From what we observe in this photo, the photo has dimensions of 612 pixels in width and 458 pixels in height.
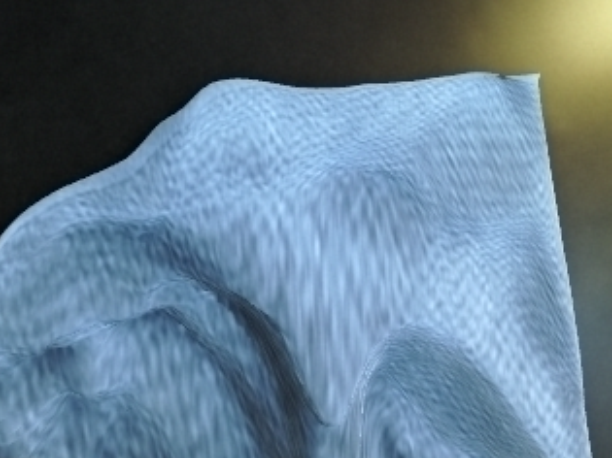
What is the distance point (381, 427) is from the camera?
0.204m

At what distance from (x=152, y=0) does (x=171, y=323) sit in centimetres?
16.7

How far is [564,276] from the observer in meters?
0.222

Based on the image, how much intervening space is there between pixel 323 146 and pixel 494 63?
0.143m

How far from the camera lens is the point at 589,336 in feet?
0.811

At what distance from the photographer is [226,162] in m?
0.177

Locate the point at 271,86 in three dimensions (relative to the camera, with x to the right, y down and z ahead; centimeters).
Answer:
(-2.0, -7.6, 20.5)

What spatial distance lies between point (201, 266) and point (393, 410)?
118mm

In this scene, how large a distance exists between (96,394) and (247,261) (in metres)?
0.076

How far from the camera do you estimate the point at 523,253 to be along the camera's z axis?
22.2cm

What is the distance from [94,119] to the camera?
187 millimetres

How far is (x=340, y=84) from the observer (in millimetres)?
228

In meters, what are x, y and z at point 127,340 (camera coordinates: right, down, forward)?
(-0.073, 0.044, 0.164)

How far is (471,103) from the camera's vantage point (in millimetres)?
246

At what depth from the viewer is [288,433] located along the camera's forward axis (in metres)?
0.152

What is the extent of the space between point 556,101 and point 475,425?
0.666 feet

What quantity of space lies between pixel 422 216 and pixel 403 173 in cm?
2.5

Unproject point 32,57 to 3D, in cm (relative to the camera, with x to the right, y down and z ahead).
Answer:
(-13.5, -8.5, 18.3)
